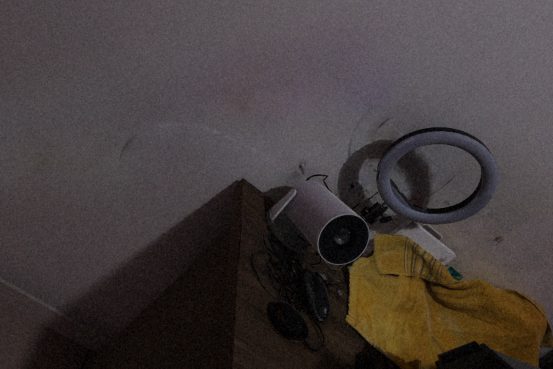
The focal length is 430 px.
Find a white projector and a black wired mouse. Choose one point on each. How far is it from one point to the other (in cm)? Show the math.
White projector: at (329, 223), depth ≈ 73.0 cm
Black wired mouse: at (311, 288), depth ≈ 75.6 cm
Gap across the image ≈ 12.2 cm
Depth gap = 75.6 - 73.0 = 2.6 cm
Distance = sqrt(gap across the image^2 + depth gap^2) = sqrt(12.2^2 + 2.6^2) = 12.5 cm
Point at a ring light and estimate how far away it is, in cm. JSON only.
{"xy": [400, 146], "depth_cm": 81.3}
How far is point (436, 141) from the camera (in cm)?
78.8
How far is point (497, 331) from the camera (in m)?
0.987
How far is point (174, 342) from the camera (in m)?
0.855
